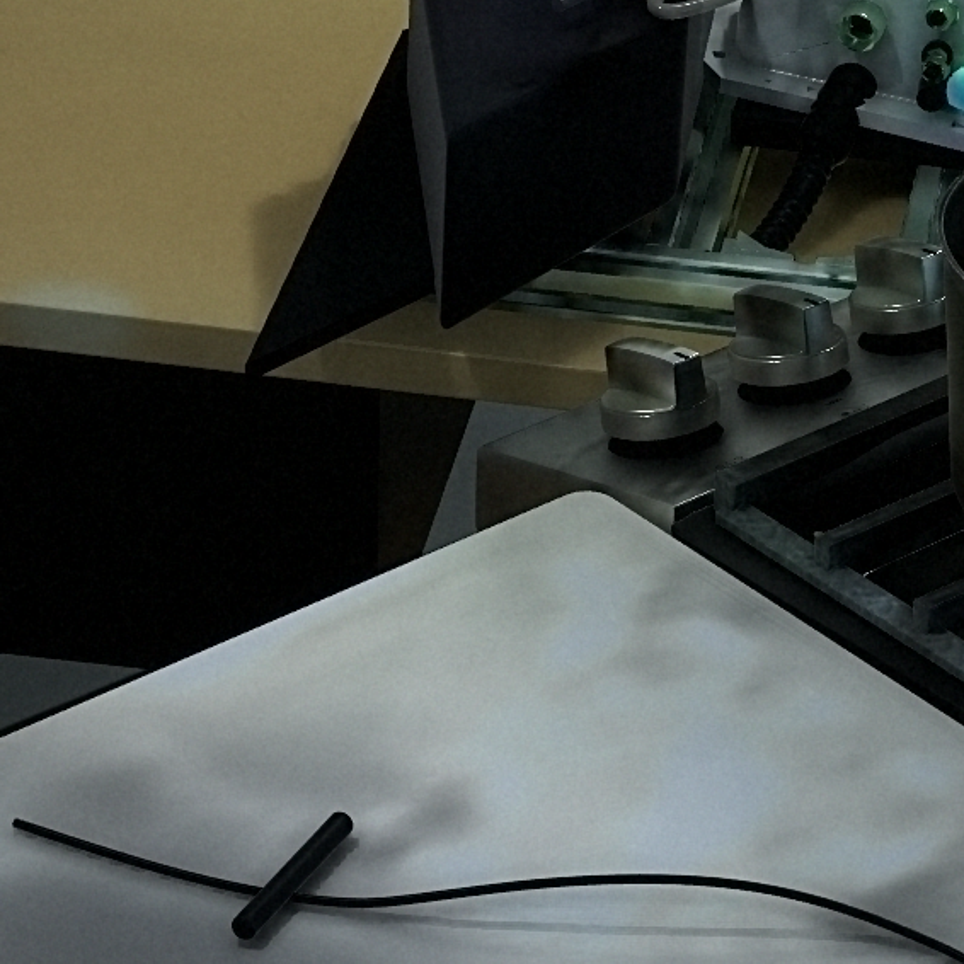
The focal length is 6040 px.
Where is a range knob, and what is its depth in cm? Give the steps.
Location: (668, 384)
Edges: (608, 385), (720, 399)
Size in pixels = √((720 − 608)² + (399 − 385)²) = 113 px
Physical size ≈ 5.1 cm
Distance from the camera = focal length × physical size / size in pixels = 6040 × 5.1 / 113 = 272.6 cm
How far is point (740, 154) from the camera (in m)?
3.126
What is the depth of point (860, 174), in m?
3.174
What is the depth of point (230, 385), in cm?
310.2
